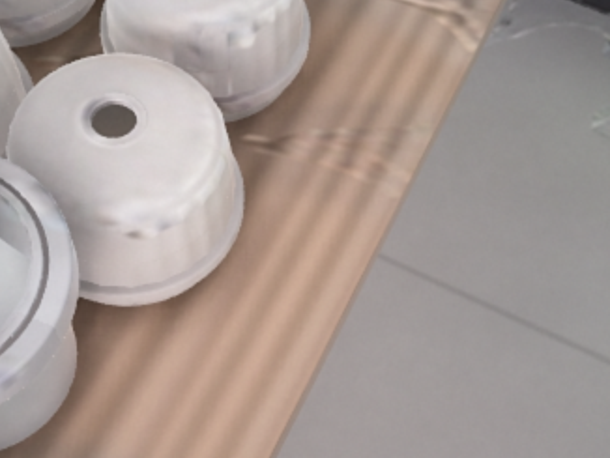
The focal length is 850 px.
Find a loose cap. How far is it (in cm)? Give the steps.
Location: (158, 199)
Edge pixels: (75, 61), (192, 285)
Apparent size = sqrt((192 - 75)^2 + (285 - 61)^2) = 253 px
True size: about 4.9 cm
Depth = focal length * true size / apparent size = 850 * 4.9 / 253 = 16.5 cm
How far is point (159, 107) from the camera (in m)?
0.16
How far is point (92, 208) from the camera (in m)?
0.15
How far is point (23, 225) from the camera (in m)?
0.14
